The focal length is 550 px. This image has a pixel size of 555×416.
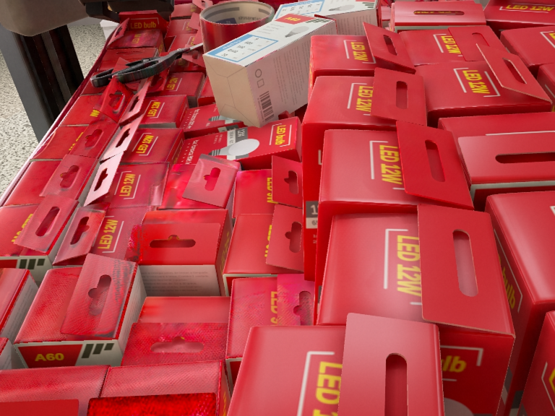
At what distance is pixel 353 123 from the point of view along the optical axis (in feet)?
0.841

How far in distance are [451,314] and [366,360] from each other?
31 millimetres

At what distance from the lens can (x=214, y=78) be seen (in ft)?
1.573

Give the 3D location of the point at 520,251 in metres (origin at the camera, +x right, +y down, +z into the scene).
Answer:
(0.083, 0.015, 0.187)

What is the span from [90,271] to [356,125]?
0.588 feet

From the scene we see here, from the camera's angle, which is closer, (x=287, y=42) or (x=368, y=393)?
(x=368, y=393)

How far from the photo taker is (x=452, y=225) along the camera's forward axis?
0.640 ft

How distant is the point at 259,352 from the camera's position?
16.6 centimetres

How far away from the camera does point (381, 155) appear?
0.771 feet

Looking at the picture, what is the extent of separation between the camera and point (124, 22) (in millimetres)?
681

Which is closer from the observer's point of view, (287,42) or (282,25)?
(287,42)

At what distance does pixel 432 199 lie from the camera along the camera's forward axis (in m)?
0.210

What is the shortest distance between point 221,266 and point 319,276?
13.3 centimetres

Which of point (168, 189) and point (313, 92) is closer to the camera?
point (313, 92)

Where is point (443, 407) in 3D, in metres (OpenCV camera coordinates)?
(0.042, 0.051, 0.140)

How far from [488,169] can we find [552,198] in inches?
1.02

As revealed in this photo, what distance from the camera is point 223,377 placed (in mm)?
278
